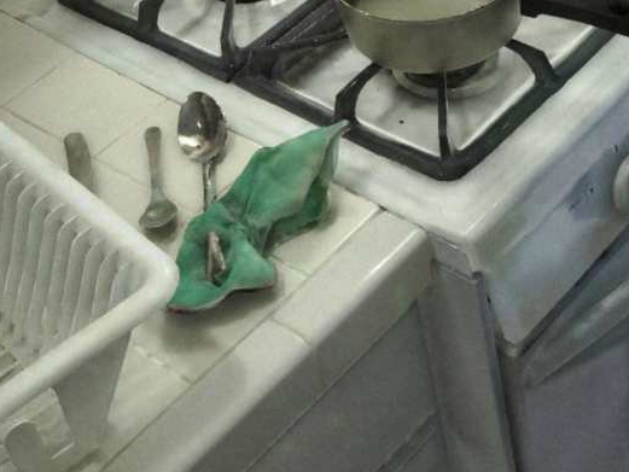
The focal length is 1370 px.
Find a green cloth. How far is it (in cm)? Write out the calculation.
Location: (248, 227)
Edges: (175, 313), (341, 138)
Size in the image = sqrt((341 - 175)^2 + (313 - 138)^2) = 241 px
Physical size: about 17.4 cm
Distance from the camera = focal length * physical size / size in the image = 1370 * 17.4 / 241 = 98.9 cm
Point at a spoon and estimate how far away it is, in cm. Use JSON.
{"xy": [204, 141], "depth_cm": 105.2}
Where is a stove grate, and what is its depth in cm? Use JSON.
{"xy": [314, 34], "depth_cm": 114.1}
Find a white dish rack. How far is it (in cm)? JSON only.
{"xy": [130, 285], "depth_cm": 81.9}
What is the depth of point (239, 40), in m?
1.198
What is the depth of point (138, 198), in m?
1.017
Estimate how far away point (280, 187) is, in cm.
95.3
